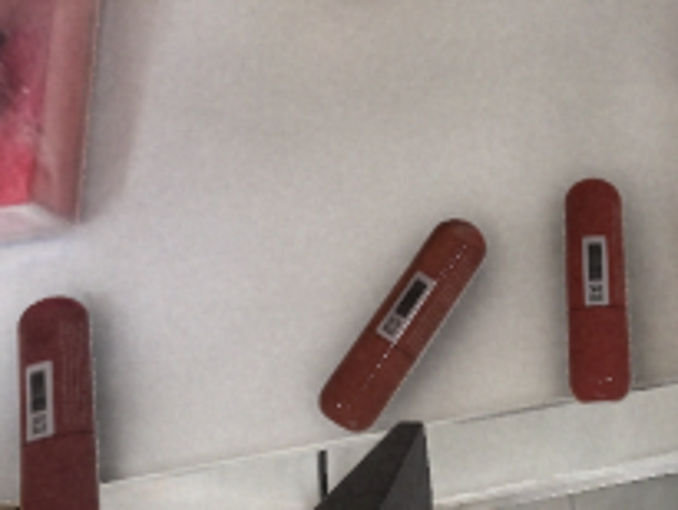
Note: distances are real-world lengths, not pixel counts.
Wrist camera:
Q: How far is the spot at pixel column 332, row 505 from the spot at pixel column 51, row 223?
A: Somewhere around 0.294 meters.
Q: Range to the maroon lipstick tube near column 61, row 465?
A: 0.321 meters or so.
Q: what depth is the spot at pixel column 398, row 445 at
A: Looks like 0.097 meters.
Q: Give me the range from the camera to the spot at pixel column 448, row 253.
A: Its depth is about 0.302 meters.
